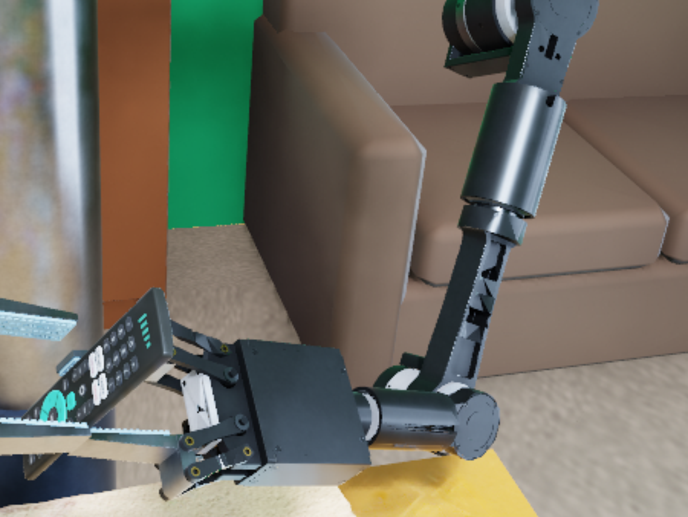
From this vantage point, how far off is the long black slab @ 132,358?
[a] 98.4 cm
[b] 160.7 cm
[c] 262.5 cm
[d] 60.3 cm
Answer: [d] 60.3 cm
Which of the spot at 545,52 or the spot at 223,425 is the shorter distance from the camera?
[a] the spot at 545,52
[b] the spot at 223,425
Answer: [b] the spot at 223,425
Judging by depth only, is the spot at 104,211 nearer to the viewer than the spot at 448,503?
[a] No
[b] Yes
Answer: [a] No
